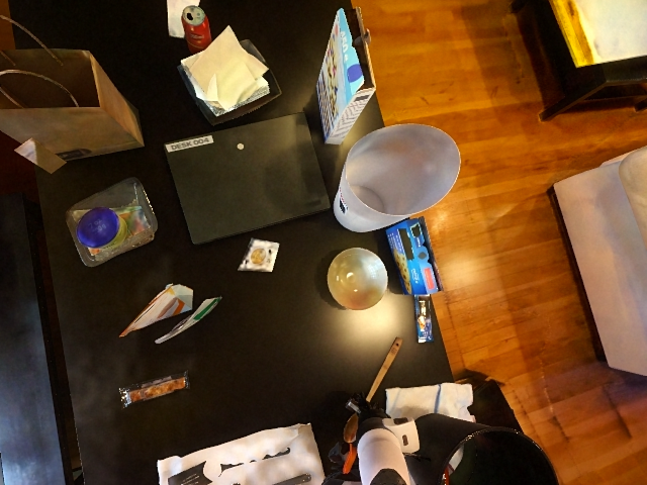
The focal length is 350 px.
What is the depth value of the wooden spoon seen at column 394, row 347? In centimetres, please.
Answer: Approx. 97.7 cm.
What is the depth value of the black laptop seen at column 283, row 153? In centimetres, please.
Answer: Approx. 98.4 cm.
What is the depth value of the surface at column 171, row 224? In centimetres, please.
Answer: Approx. 92.2 cm.
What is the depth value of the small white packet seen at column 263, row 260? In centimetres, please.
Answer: Approx. 95.0 cm.
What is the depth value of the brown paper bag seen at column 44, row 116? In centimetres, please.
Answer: Approx. 68.6 cm.
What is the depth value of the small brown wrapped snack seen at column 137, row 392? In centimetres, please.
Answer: Approx. 83.0 cm.
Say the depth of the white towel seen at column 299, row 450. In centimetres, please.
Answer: Approx. 87.2 cm.
